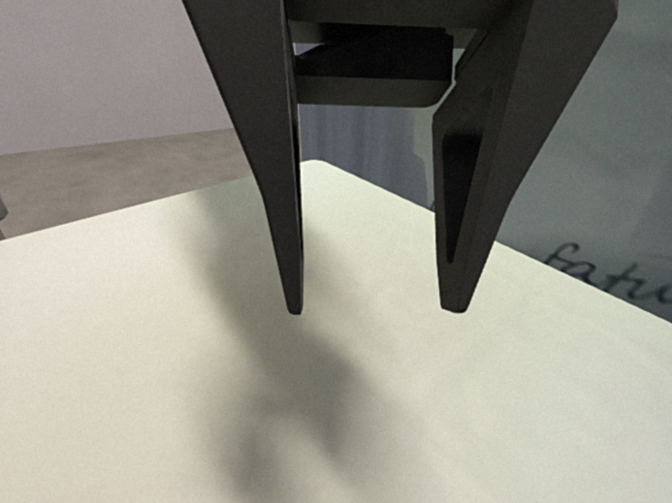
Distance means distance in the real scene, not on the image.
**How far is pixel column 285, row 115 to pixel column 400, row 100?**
Roughly 2.8 inches.

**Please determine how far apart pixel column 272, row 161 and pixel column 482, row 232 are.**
Roughly 2.2 inches.

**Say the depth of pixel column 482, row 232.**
Roughly 3.8 inches.

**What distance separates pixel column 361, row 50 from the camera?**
Roughly 4.9 inches.

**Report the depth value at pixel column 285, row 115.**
Roughly 3.2 inches.

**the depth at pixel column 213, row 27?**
Roughly 3.0 inches.

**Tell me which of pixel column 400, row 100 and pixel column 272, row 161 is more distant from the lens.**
Pixel column 400, row 100.

